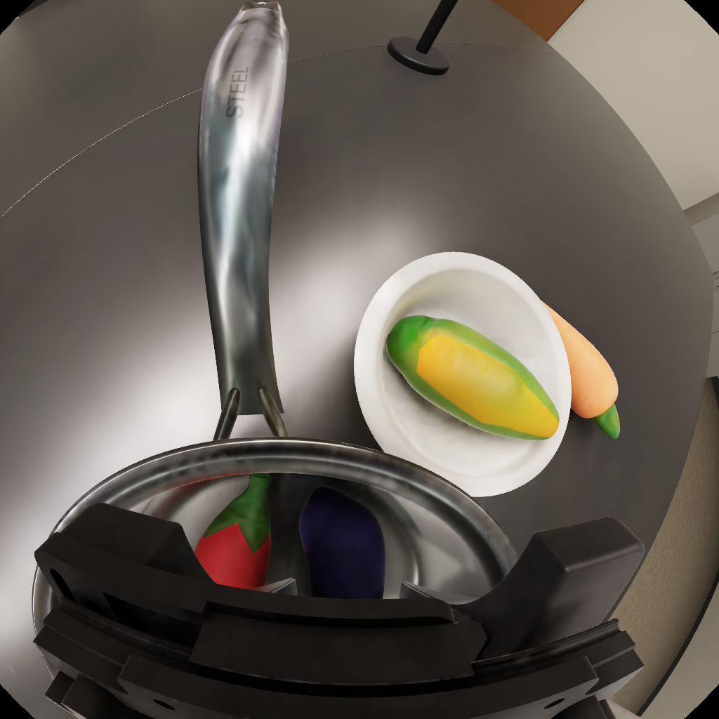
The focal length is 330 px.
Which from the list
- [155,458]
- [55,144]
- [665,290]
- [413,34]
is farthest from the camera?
[665,290]

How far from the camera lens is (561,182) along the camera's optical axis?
26.8cm

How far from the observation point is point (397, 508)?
0.160 meters

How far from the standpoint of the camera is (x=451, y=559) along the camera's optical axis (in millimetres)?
128

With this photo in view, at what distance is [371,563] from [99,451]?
0.144m

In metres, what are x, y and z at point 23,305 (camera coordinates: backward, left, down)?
(-0.125, 0.200, -0.032)

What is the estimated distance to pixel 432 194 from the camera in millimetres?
211

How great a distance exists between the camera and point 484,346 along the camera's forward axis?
14.5cm

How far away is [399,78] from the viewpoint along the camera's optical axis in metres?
0.232

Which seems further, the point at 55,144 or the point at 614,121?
the point at 614,121

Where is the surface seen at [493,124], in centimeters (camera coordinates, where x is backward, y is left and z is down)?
(-25.4, -13.2, -23.2)

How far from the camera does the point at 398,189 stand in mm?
204

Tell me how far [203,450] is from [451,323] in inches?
4.74

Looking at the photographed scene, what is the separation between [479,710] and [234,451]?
74 millimetres

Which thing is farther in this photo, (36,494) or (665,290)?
(665,290)

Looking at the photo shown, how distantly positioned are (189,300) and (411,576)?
19.4 centimetres

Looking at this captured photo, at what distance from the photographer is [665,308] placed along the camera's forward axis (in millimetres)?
302
